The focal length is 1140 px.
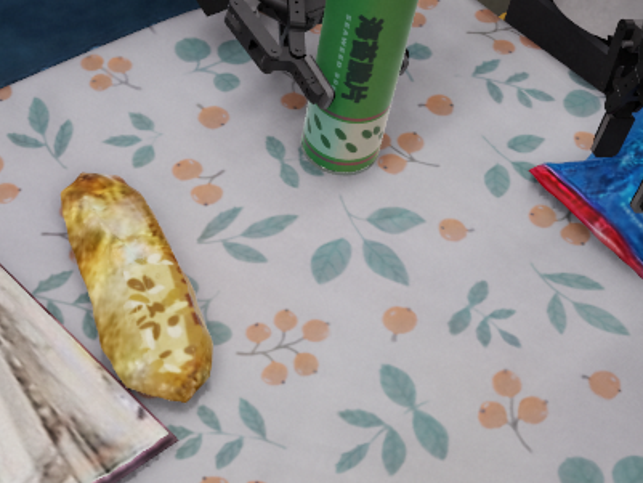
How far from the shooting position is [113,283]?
811 millimetres

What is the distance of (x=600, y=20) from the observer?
106.2 centimetres

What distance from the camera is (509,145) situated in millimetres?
977

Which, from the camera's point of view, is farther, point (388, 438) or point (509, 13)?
point (509, 13)

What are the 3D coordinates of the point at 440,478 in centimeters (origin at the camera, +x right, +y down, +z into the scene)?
(8.1, 16.2, 78.1)

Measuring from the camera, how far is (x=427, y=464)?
786mm

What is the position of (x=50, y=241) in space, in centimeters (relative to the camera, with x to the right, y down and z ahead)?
(-20.5, 0.0, 85.5)

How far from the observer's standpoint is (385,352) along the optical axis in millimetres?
836

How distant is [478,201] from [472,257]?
5.8 cm

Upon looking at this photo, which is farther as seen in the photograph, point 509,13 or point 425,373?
point 509,13

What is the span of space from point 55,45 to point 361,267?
33.7cm

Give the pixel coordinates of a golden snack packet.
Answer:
(169,320)

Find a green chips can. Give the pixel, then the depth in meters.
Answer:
(369,79), 0.846 meters

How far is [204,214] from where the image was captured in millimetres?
890

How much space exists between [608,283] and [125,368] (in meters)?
0.38

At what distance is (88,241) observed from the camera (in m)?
0.83

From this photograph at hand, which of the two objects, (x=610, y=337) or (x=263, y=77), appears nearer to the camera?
(x=610, y=337)

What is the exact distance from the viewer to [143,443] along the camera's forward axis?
29.86 inches

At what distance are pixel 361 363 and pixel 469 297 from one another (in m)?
0.11
